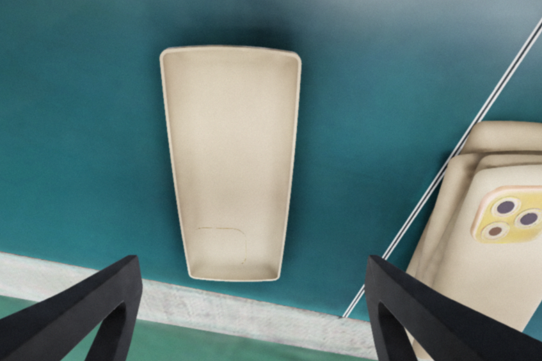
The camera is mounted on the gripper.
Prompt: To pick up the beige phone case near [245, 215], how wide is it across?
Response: 0.056 metres.

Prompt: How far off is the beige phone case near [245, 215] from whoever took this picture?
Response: 0.207 metres.

